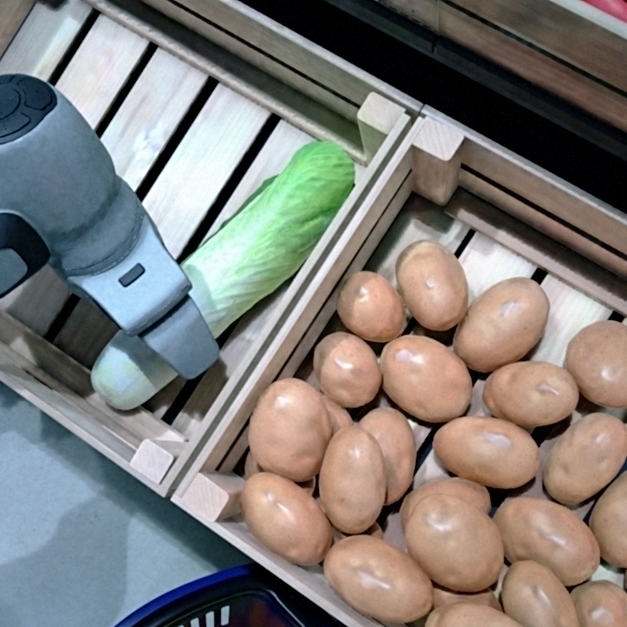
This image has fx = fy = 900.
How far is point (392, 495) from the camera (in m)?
0.755
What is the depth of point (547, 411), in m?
0.724
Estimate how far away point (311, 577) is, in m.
0.739
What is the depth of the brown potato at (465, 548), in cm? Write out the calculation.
Actual size ≈ 8.2 cm
Edges: (408, 519), (502, 567)
Size in pixels = sqrt((502 - 408)^2 + (567 - 519)^2) = 106 px
Depth = focal length * actual size / size in pixels = 900 * 8.2 / 106 = 69.6 cm
